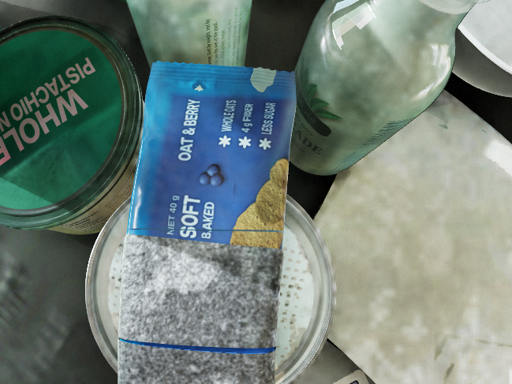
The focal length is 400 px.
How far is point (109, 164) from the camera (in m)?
0.136
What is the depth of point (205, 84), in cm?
12.6
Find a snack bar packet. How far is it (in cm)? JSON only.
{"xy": [242, 139], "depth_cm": 11.1}
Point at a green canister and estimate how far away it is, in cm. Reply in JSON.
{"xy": [77, 129], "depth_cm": 13.8}
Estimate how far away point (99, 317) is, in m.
0.131
